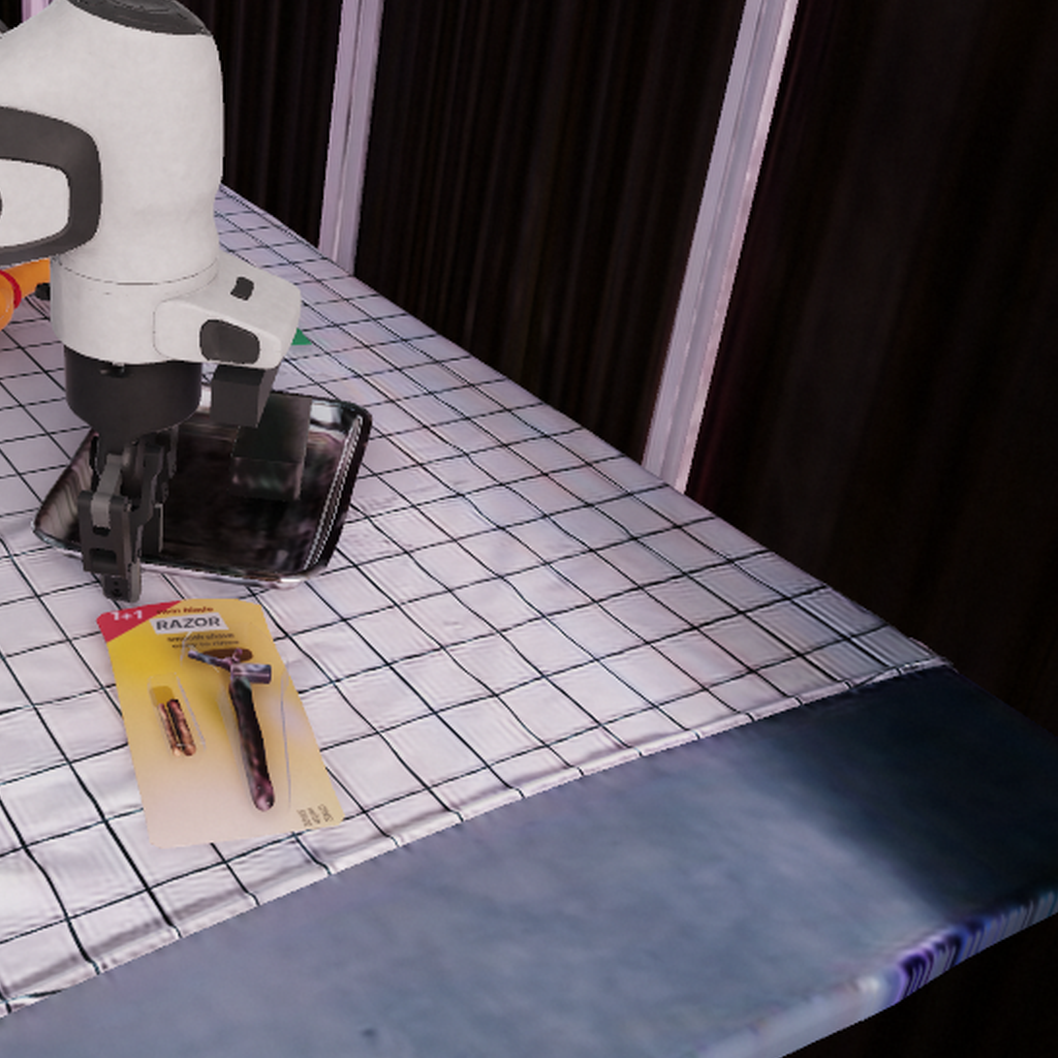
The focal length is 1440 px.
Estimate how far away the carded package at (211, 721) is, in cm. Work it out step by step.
Physical size ≈ 9.5 cm
Edge pixels: (128, 741), (300, 700)
Size in pixels = √((300 - 128)² + (741 - 700)²) = 177 px
Distance from the camera = focal length × physical size / size in pixels = 1440 × 9.5 / 177 = 77.3 cm
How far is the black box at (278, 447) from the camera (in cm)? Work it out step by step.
Physical size ≈ 4.9 cm
Edge pixels: (234, 441), (305, 451)
Size in pixels = √((305 - 234)² + (451 - 441)²) = 72 px
Distance from the camera = focal length × physical size / size in pixels = 1440 × 4.9 / 72 = 98.0 cm
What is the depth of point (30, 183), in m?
0.659
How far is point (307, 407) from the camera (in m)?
1.023
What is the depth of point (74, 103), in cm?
66.5
